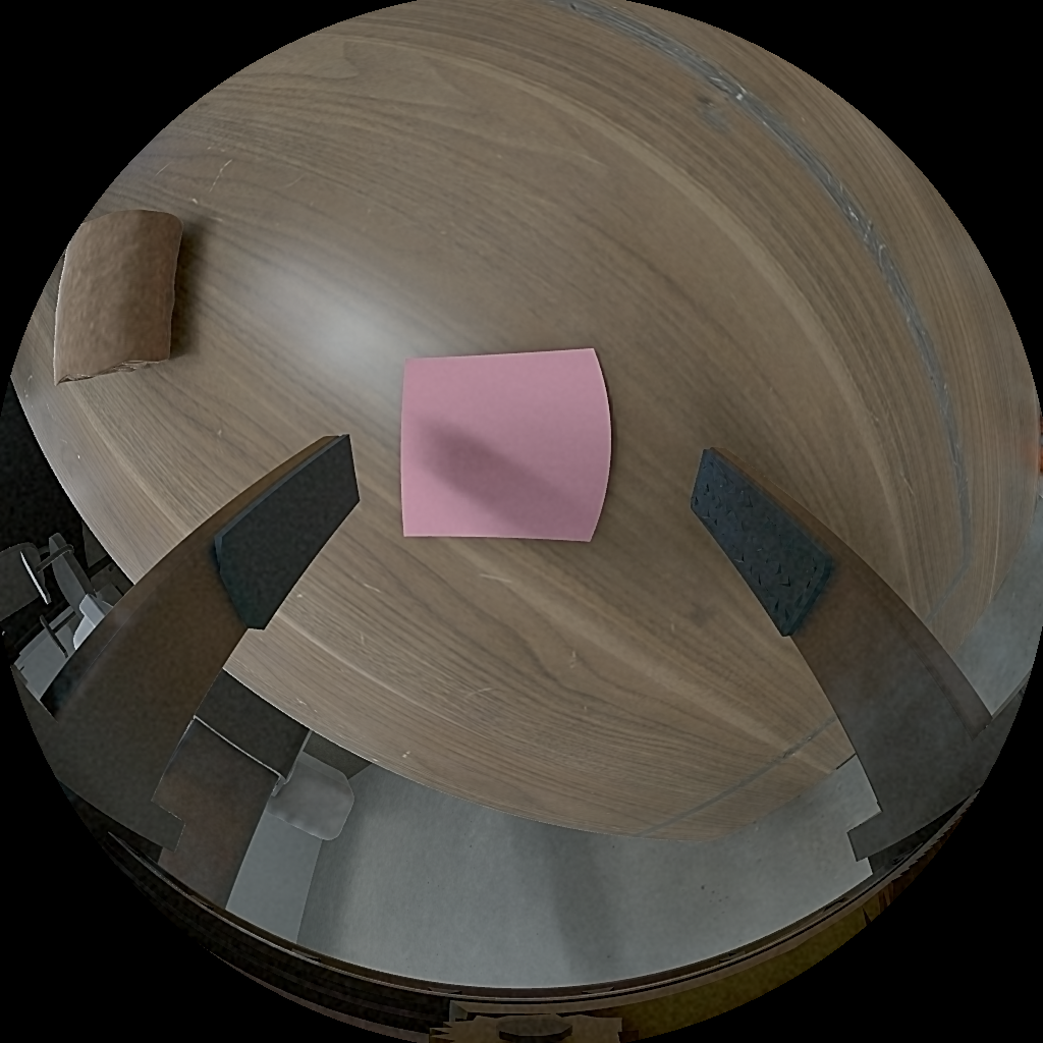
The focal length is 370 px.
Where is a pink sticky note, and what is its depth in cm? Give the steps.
Pixel: (502, 424)
Endpoints: (401, 445), (610, 445)
Size in pixels = 610 - 401 = 209 px
Physical size ~ 7.8 cm
Distance = focal length * physical size / size in pixels = 370 * 7.8 / 209 = 13.8 cm
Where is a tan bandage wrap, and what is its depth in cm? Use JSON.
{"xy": [157, 327], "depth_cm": 8.8}
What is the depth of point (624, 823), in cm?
28.8
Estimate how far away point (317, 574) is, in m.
0.160
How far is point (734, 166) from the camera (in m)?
0.081
